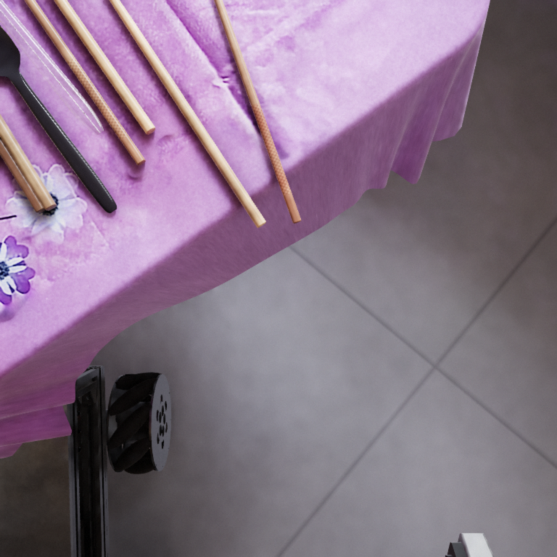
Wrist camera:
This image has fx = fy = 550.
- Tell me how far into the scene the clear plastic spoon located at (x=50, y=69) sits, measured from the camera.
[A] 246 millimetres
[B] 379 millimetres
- [B]
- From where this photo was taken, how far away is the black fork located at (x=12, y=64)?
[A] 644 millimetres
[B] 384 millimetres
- [B]
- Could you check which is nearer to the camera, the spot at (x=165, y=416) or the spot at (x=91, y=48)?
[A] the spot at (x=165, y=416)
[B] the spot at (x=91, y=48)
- [B]
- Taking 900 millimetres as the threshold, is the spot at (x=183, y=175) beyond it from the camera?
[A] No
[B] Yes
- [A]
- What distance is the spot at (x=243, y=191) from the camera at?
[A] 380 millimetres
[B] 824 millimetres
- [A]
